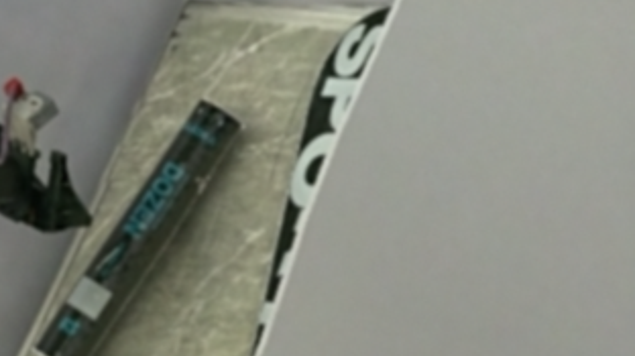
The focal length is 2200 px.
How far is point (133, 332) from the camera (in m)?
2.802
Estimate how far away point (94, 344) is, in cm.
279.2
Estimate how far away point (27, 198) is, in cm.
264.4
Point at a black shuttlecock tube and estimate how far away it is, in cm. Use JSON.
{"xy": [167, 200], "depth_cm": 281.0}
